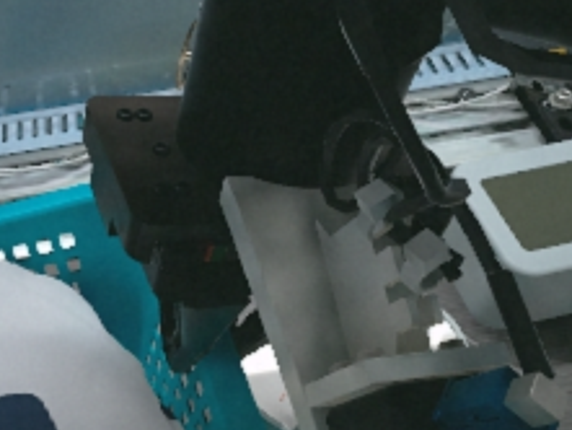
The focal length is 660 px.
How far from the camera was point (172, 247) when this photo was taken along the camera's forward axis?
0.170 metres

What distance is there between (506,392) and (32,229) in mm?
208

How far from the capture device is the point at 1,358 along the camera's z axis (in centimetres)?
21.9

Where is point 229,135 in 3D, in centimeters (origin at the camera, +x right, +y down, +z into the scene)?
(-1.5, -2.1, 17.2)

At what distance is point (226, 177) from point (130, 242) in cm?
3.0

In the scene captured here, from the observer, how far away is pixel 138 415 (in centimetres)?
22.7

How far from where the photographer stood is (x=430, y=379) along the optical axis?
0.143 metres

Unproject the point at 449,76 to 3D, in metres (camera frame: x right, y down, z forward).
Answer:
(0.109, -0.097, 0.502)

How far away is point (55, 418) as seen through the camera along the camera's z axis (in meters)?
0.214

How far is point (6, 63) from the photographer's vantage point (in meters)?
0.484

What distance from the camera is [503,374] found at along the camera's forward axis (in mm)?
129

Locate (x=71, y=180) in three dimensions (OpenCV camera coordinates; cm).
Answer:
(-14.3, -2.4, 42.0)

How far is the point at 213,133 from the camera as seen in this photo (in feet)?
0.574

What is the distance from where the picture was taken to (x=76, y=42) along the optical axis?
1.651ft
